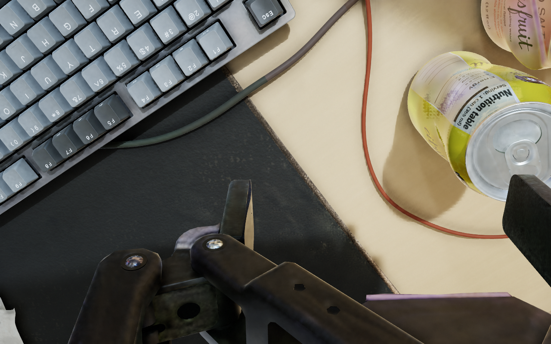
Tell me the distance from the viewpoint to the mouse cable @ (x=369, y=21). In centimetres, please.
31.7 centimetres, roughly.
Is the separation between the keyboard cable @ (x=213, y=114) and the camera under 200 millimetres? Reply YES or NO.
NO.
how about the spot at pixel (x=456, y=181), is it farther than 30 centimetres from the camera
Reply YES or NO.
YES.
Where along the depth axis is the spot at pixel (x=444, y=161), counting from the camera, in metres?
Depth: 0.363 metres.
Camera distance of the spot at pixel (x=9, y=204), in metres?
Close to 0.352 metres.
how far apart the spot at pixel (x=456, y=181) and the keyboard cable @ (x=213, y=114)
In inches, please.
7.6 inches or so.
